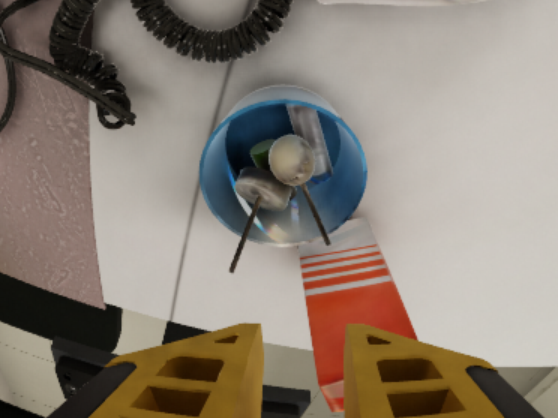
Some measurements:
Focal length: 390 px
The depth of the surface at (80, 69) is 13.4cm.
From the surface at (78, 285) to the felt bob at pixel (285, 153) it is 16.8cm.
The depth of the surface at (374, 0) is 11.8cm.
